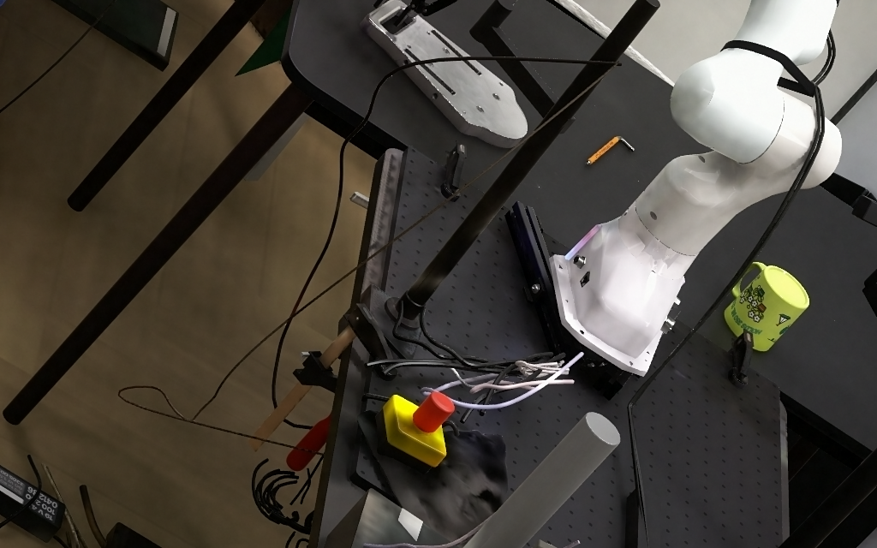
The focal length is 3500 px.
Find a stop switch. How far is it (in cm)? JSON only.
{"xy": [417, 439], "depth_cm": 419.1}
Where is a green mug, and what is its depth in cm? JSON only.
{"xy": [767, 317], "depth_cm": 508.1}
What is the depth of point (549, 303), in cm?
469.1
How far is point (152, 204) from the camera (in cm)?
591.2
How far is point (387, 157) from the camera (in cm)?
480.4
